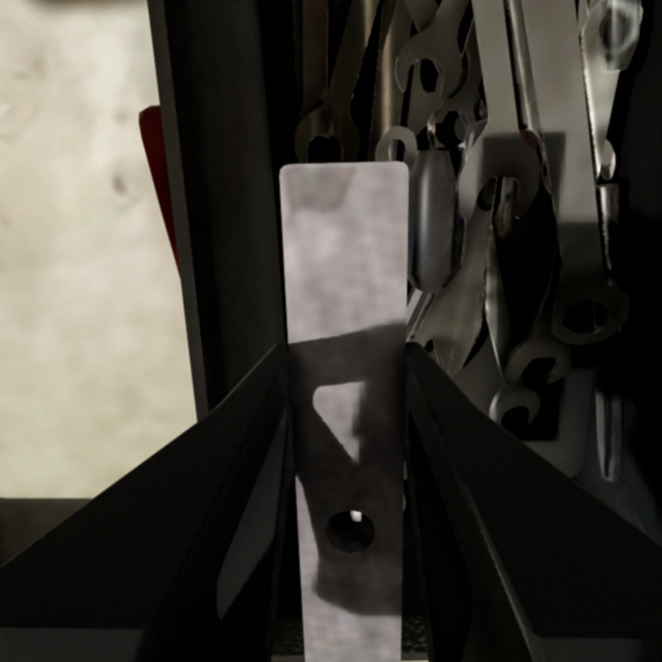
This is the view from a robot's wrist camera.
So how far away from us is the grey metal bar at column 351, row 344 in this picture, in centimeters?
About 11.1 cm from the camera.
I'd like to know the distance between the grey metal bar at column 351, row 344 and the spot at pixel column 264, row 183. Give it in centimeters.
~13.4 cm
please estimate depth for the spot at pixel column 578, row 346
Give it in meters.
0.262 m.
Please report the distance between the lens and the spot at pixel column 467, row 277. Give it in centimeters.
23.1 cm.
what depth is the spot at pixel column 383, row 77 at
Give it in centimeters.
22.2 cm.
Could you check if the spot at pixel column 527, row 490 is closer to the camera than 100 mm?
Yes
